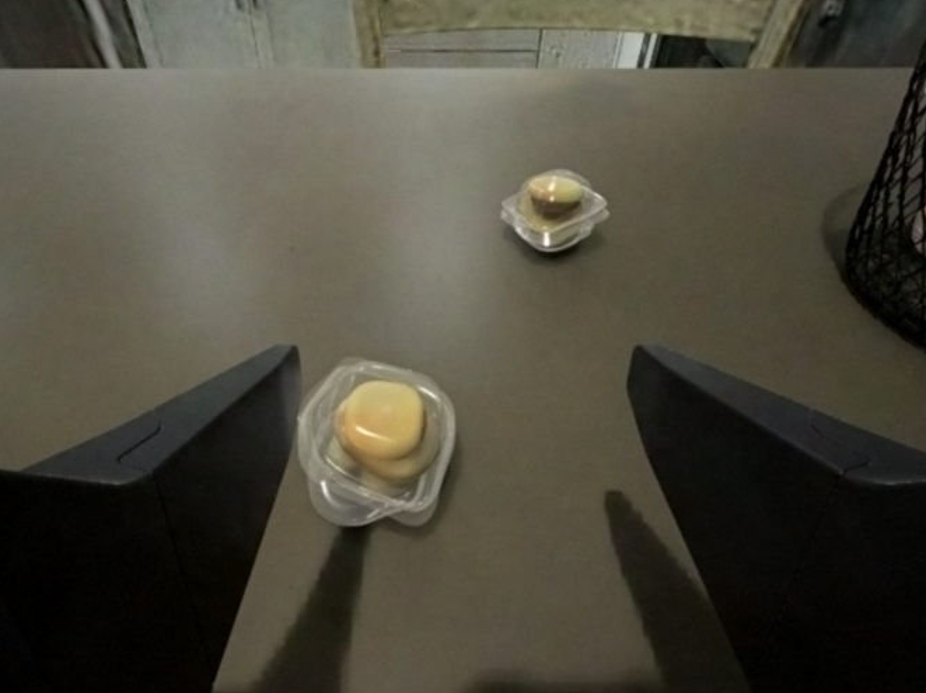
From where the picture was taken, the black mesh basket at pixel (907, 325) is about 214 mm away.
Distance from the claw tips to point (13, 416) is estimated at 157 mm.
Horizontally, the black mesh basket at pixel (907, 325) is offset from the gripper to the right.
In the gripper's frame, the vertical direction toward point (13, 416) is down.
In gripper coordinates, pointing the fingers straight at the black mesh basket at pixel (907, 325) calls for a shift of 171 mm to the right and 35 mm down.
